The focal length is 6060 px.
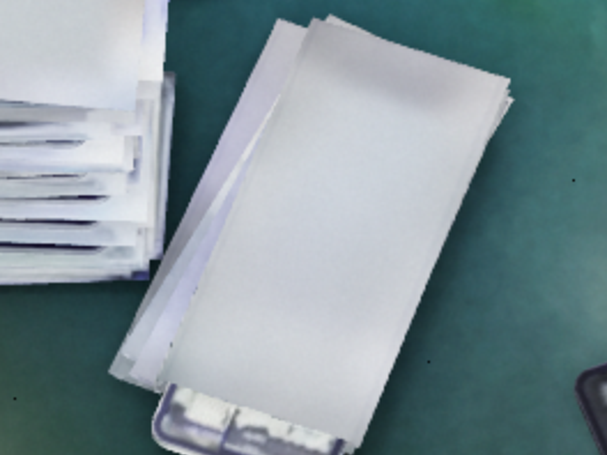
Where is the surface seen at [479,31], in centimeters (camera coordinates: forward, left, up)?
(254.7, -7.4, 8.3)

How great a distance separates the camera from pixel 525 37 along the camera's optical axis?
254.4cm

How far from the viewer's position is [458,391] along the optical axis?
246.8 centimetres

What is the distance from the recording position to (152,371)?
2.456 meters

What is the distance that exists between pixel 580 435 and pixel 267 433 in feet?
0.427

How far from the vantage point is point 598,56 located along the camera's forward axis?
2.539 m

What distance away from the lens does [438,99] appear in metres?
2.497

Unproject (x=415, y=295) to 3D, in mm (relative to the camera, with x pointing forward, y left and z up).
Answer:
(2456, -45, -27)

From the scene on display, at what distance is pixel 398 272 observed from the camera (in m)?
2.460

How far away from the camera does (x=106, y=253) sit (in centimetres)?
248.0

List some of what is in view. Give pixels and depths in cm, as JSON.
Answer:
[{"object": "white rectangular sheet", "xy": [332, 263], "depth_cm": 246.3}, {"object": "rounded rectangular slab", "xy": [212, 419], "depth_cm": 243.2}]

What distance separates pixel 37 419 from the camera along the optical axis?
246.7 centimetres
